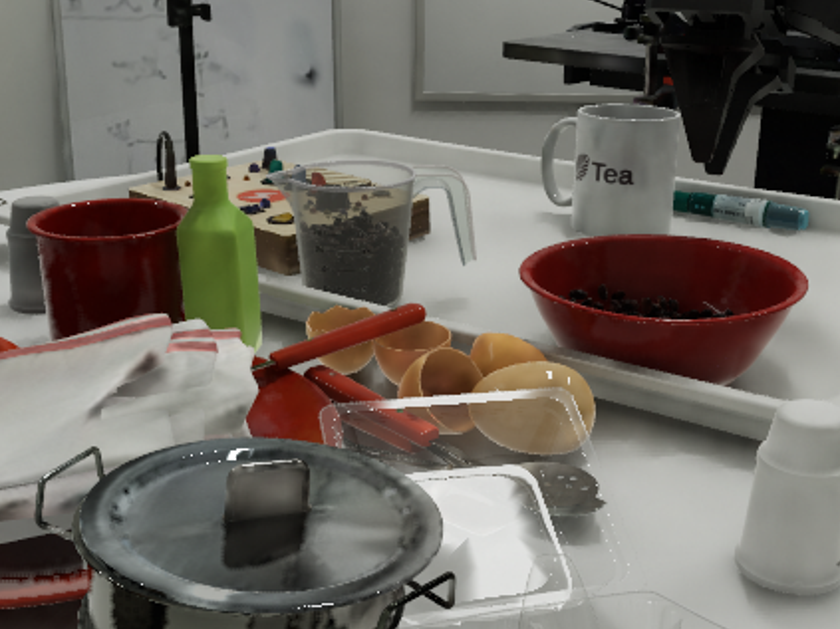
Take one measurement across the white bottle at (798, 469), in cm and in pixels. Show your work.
Actual span ≈ 7.8 cm
Edge pixels: (787, 592), (805, 399)
Apparent span = √((805 - 787)² + (592 - 399)²) = 194 px
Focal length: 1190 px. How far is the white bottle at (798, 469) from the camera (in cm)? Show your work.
Depth = focal length · actual span / apparent span = 1190 · 7.8 / 194 = 47.8 cm
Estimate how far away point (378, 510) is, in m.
0.36
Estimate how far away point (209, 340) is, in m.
0.51
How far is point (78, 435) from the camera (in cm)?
45.8
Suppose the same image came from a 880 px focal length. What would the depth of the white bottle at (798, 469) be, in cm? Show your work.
Depth = focal length · actual span / apparent span = 880 · 7.8 / 194 = 35.4 cm
